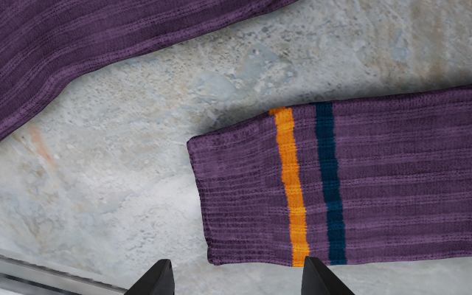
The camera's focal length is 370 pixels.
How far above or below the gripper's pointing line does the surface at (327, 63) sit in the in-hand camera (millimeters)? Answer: up 31
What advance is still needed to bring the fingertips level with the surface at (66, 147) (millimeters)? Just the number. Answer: 120
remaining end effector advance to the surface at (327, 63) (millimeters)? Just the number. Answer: 113
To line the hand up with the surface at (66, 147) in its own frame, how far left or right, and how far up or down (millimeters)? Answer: left 97, down 19
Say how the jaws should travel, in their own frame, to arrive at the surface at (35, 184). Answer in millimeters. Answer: left 119, down 42, forward 118
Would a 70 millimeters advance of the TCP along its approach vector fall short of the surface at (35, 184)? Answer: Yes
